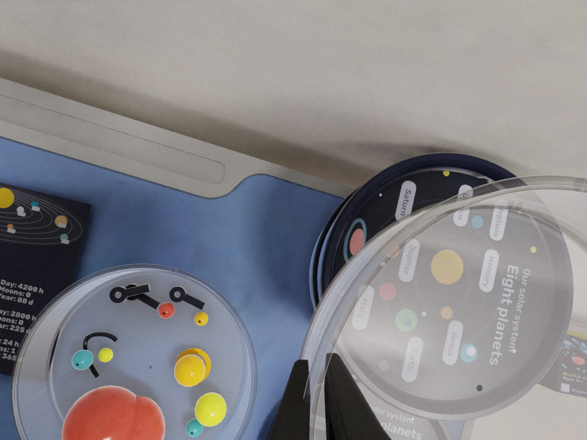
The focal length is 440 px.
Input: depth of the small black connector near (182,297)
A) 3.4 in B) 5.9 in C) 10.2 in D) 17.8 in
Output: C
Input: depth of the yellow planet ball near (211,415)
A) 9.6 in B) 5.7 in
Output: A
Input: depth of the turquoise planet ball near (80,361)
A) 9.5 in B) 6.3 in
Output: A
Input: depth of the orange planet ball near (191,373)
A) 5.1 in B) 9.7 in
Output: B
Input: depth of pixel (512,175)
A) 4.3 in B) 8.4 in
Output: B
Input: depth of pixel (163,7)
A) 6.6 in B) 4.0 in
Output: A
